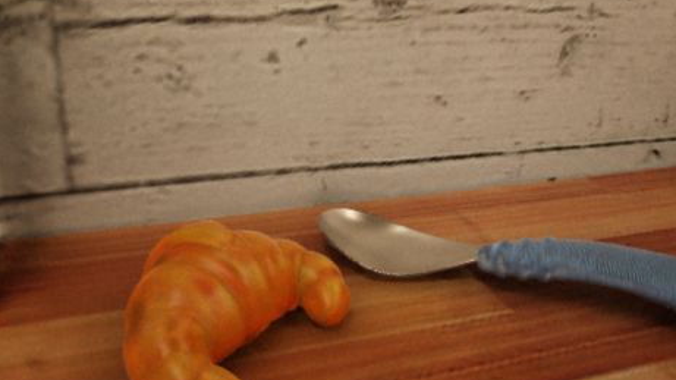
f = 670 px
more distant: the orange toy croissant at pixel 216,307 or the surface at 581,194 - the surface at 581,194
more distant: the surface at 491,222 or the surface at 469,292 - the surface at 491,222
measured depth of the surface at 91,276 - 19 centimeters
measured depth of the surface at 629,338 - 17 centimeters
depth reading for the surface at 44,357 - 15 centimeters
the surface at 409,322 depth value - 18 centimeters
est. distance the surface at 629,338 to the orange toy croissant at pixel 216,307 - 11 centimeters
